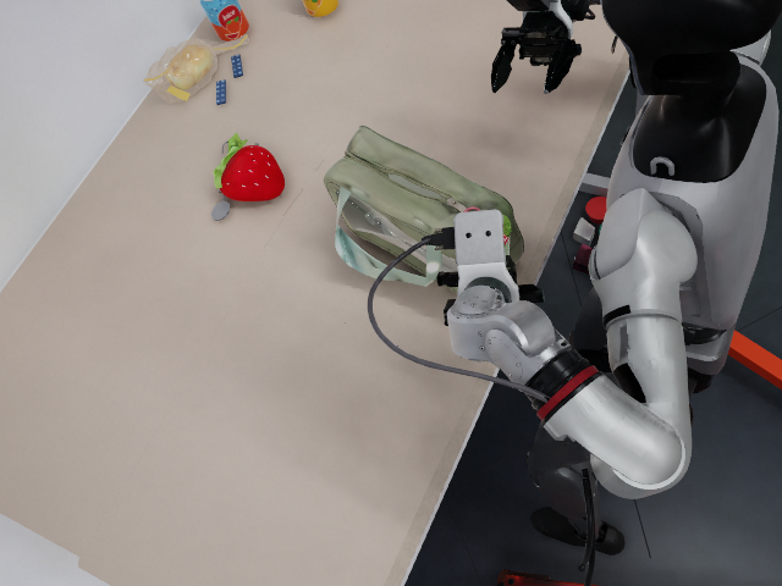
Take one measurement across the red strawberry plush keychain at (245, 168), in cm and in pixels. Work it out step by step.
Real span ≈ 9.9 cm
Opposite edges: (213, 181), (274, 157)
Span in pixels = √((274 - 213)² + (181 - 157)²) = 66 px
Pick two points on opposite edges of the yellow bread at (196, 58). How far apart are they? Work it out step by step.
Real span ≈ 8.0 cm
Opposite edges: (180, 42), (212, 75)
Span in pixels = √((212 - 180)² + (75 - 42)²) = 46 px
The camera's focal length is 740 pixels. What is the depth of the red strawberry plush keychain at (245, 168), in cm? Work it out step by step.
Distance from the camera = focal length × real span / span in pixels = 740 × 9.9 / 66 = 111.0 cm
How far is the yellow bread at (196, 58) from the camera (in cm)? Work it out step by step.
Distance from the camera = focal length × real span / span in pixels = 740 × 8.0 / 46 = 128.7 cm
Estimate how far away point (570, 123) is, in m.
1.101
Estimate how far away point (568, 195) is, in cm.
103.9
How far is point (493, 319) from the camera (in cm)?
65.1
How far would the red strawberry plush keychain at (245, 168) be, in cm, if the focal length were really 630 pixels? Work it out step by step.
Distance from the camera = focal length × real span / span in pixels = 630 × 9.9 / 66 = 94.5 cm
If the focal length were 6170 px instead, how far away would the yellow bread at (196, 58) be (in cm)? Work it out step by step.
Distance from the camera = focal length × real span / span in pixels = 6170 × 8.0 / 46 = 1073.0 cm
